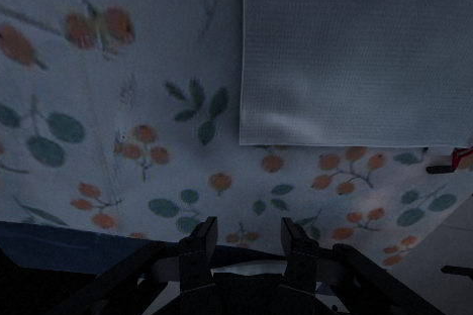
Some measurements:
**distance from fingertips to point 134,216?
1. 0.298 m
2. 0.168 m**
2.

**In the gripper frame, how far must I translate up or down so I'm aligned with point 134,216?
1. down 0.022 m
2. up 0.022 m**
1.

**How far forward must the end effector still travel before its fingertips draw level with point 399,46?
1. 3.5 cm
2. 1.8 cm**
2.

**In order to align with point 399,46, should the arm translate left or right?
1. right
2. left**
1.

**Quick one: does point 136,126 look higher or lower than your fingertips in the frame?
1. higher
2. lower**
1.

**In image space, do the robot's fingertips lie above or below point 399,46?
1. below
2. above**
1.

